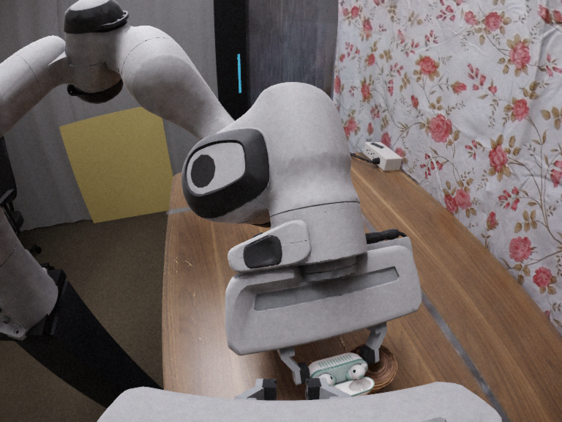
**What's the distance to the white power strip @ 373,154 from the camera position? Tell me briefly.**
Close to 89.2 centimetres.

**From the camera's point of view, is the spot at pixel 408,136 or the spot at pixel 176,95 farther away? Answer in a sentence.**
The spot at pixel 408,136 is further.

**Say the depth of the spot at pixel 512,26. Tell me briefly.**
35.0 centimetres or so.

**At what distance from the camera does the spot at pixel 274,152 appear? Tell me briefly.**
24.0 centimetres or so.

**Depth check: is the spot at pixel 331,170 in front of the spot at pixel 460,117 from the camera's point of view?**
yes

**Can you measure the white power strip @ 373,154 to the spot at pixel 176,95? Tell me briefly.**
Approximately 71.2 centimetres.

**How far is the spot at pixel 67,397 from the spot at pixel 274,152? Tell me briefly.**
Looks like 157.7 centimetres.

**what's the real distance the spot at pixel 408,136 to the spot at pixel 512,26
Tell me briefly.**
About 48.0 centimetres, straight-line.

